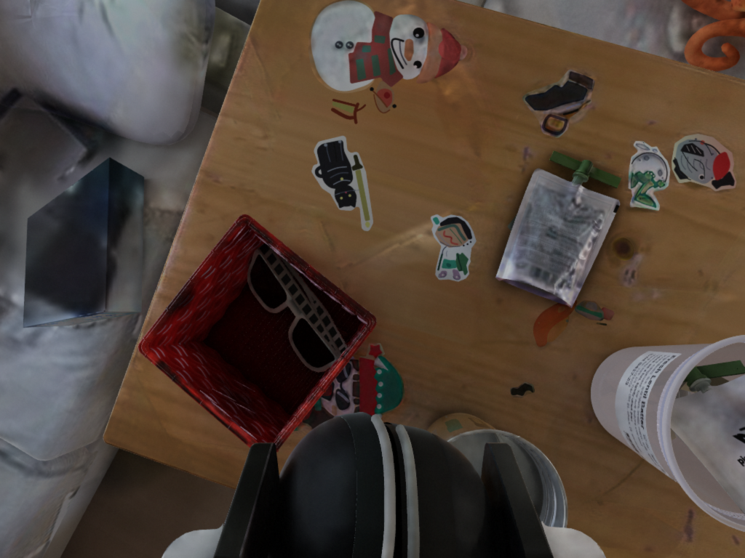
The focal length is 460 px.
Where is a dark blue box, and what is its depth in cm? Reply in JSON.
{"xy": [99, 244], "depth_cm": 90.4}
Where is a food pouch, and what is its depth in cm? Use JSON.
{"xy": [552, 205], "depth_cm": 41.2}
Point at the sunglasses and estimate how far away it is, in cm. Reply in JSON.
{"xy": [310, 323], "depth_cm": 38.1}
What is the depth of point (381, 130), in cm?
44.0
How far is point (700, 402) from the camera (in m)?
0.313
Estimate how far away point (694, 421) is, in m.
0.303
